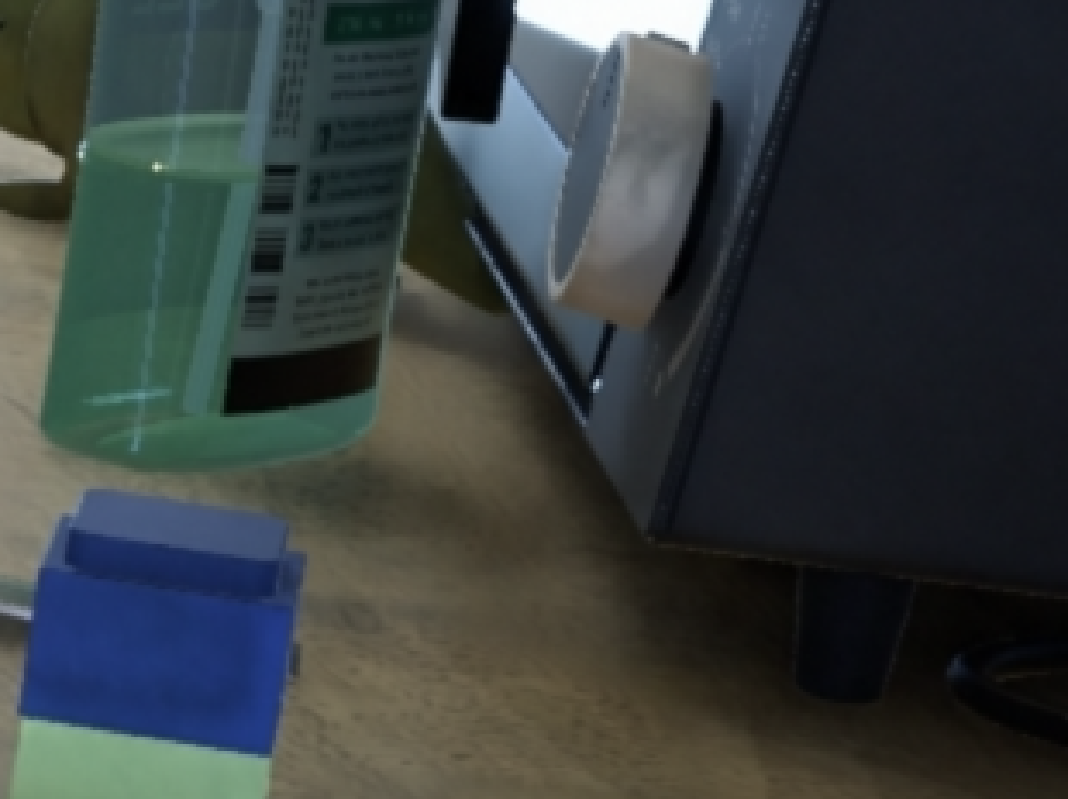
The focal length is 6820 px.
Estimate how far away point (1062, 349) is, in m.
0.985
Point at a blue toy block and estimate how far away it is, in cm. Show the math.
Pixel: (177, 611)
Edges: (35, 597), (292, 640)
Size in pixels = √((292 − 35)² + (640 − 597)²) = 261 px
True size ≈ 3.2 cm
Distance from the camera = focal length × true size ÷ size in pixels = 6820 × 3.2 ÷ 261 = 83.6 cm
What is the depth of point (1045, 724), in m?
0.987
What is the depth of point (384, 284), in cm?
112.1
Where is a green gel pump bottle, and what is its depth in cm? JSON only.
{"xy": [304, 156], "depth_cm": 109.1}
